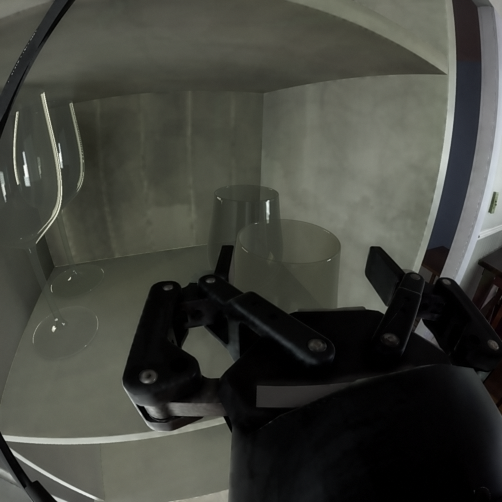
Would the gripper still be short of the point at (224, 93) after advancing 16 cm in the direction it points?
Yes
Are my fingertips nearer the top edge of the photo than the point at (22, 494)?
Yes
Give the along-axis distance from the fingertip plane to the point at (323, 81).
10.8 cm
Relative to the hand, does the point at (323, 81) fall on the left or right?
Right
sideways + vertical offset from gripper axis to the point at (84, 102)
Left 25.1 cm; up 13.9 cm
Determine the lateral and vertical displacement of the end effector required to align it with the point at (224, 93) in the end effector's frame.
Left 7.0 cm; up 13.4 cm
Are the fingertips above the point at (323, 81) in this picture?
No
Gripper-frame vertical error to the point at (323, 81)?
Up 13.2 cm
